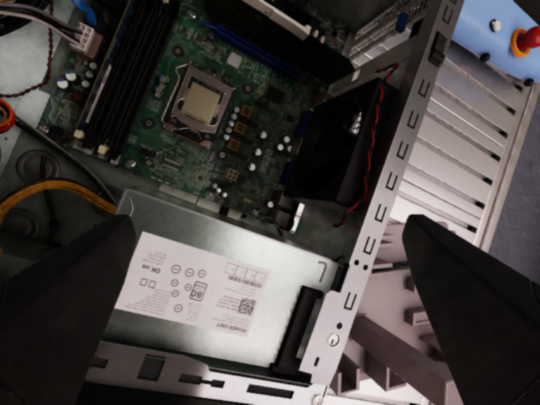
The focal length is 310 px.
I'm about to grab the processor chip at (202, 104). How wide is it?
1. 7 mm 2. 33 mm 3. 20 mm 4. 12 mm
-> 2
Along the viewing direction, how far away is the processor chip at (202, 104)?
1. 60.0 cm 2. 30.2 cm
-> 2
